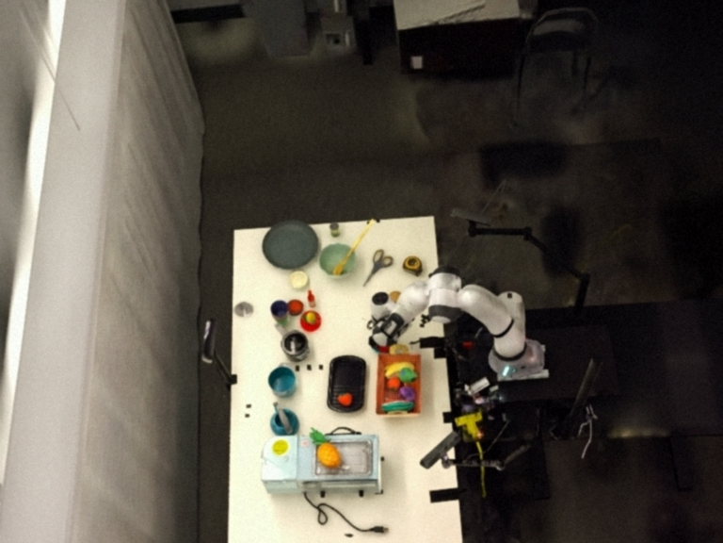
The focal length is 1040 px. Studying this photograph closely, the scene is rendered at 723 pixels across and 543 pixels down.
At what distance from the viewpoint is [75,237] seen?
8.967ft

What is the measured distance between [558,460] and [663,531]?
1.836 feet

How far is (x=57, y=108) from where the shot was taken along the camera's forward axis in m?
2.95

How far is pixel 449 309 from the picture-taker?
3.72 meters

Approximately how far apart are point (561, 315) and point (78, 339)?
2378 mm

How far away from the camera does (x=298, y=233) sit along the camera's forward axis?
4.73 meters

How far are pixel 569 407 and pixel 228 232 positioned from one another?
229.3cm

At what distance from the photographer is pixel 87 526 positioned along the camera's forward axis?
10.529ft

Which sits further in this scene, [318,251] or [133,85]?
[318,251]

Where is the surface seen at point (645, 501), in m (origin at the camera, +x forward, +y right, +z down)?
(4.796, 1.314, 1.065)

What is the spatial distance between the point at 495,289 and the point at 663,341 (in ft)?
4.09

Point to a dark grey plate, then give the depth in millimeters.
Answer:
(291, 238), 4720 millimeters

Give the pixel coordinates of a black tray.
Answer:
(343, 370)

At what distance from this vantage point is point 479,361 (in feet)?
14.11

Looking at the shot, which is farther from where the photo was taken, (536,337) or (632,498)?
(632,498)

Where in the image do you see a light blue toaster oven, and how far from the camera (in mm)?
(297, 457), 3993 mm

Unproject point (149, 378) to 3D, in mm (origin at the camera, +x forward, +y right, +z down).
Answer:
(4167, -854, 430)

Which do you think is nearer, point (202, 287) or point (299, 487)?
point (299, 487)

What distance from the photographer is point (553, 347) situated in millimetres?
4303

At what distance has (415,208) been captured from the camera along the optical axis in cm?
566.6
